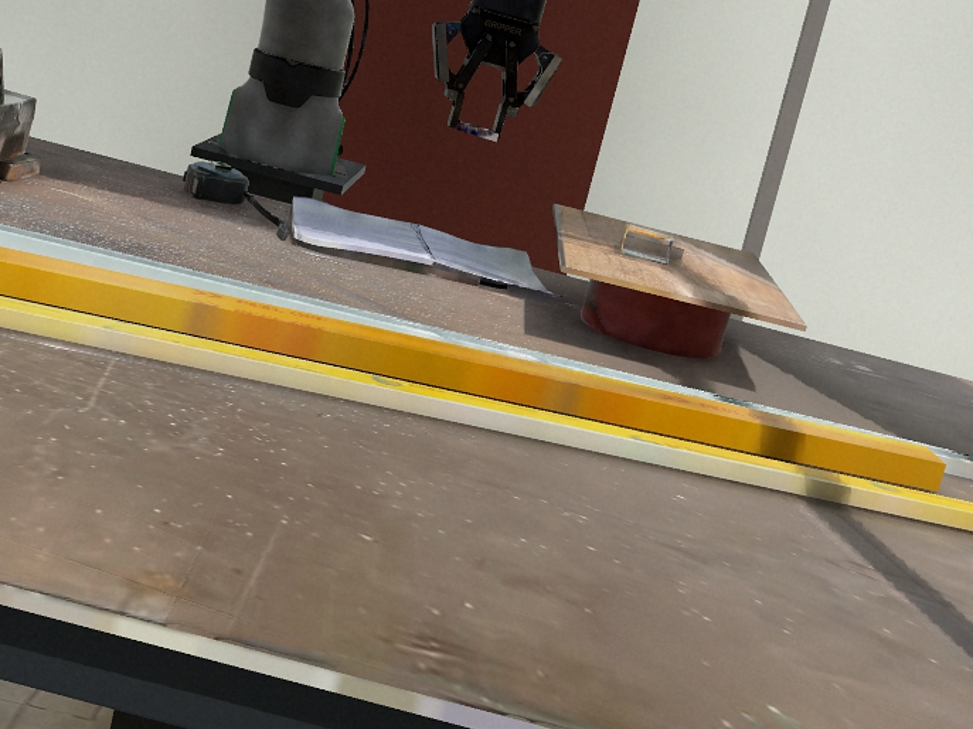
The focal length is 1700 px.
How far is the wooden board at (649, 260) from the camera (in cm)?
172.9
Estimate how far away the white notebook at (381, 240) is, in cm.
194.9
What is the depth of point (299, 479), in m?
1.06
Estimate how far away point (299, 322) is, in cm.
134.5
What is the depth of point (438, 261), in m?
1.79
